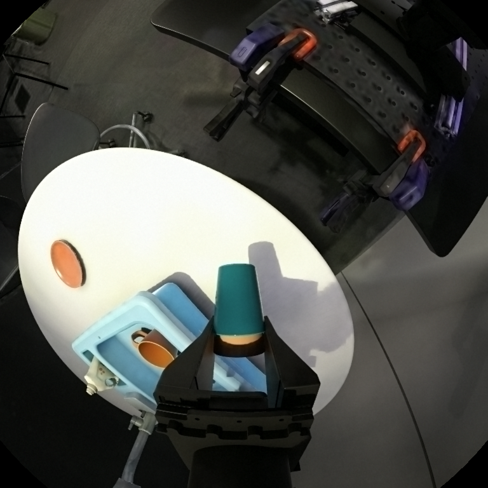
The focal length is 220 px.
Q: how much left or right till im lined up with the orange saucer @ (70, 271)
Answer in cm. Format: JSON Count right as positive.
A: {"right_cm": -33.7}
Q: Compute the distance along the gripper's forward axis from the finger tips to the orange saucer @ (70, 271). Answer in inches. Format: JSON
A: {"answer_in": 5.9}
